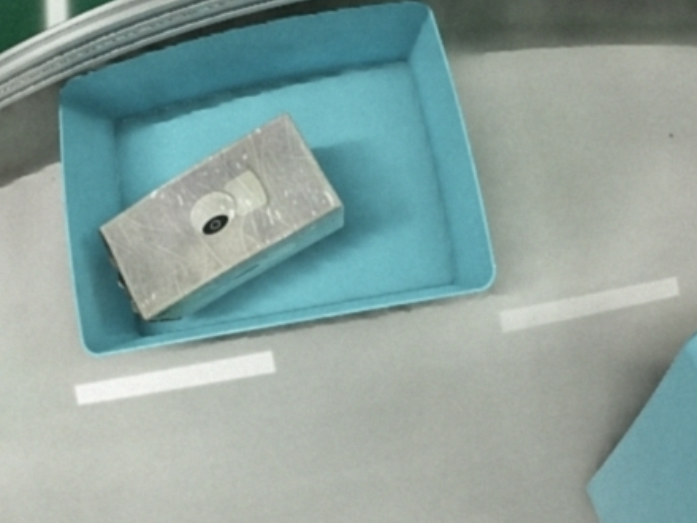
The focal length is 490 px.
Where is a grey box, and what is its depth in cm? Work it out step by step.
Location: (195, 224)
Edge pixels: (118, 281), (319, 166)
Size in pixels = sqrt((319 - 118)^2 + (281 - 166)^2) = 232 px
Real size: about 17.1 cm
Depth = focal length * real size / size in pixels = 490 * 17.1 / 232 = 36.1 cm
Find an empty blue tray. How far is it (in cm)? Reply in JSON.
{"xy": [661, 490], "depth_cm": 25.2}
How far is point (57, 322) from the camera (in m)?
0.456
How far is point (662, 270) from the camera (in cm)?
40.9
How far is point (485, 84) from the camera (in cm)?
41.6
